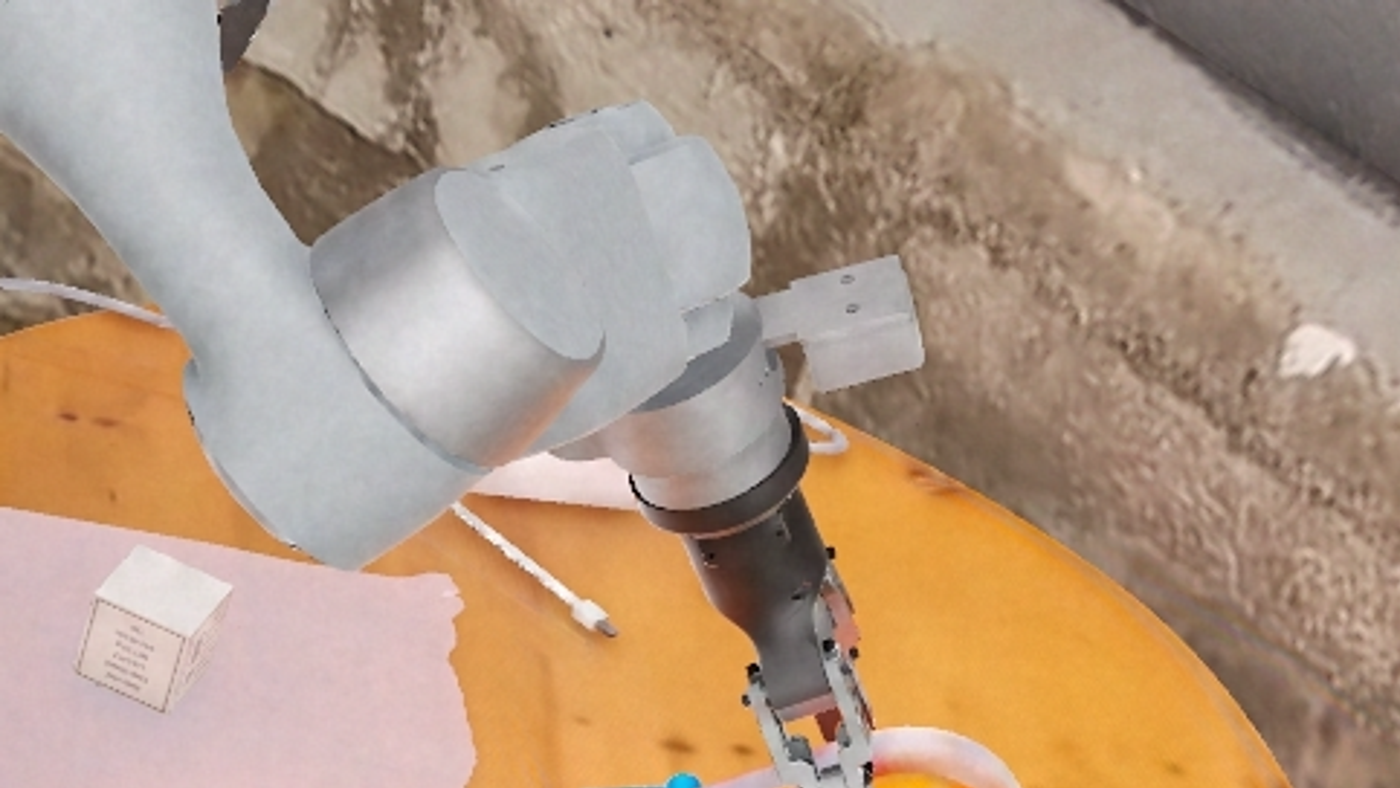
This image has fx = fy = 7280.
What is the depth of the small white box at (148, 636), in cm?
299.2
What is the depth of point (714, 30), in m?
3.507
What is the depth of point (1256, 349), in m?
3.364
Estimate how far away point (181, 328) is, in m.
2.300
